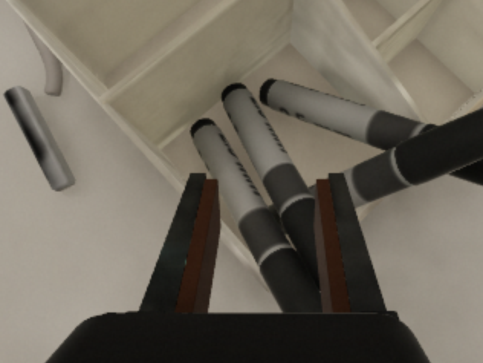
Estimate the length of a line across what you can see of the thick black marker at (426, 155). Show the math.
Physical size ≈ 1.9 cm
Endpoints: (417, 134), (436, 178)
Size in the image = √((436 - 417)² + (178 - 134)²) = 48 px
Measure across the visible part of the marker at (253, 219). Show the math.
Physical size ≈ 1.7 cm
Endpoints: (238, 228), (270, 210)
Size in the image = √((270 - 238)² + (228 - 210)²) = 37 px
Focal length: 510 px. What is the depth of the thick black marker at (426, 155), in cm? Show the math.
Depth = focal length × physical size / size in the image = 510 × 1.9 / 48 = 20.2 cm
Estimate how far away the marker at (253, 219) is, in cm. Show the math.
Depth = focal length × physical size / size in the image = 510 × 1.7 / 37 = 23.4 cm
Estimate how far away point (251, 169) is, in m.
0.29
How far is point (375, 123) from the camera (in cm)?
23.5
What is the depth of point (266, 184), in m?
0.24
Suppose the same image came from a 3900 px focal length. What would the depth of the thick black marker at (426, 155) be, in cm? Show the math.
Depth = focal length × physical size / size in the image = 3900 × 1.9 / 48 = 154.4 cm
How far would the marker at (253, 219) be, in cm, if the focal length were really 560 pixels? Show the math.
Depth = focal length × physical size / size in the image = 560 × 1.7 / 37 = 25.7 cm
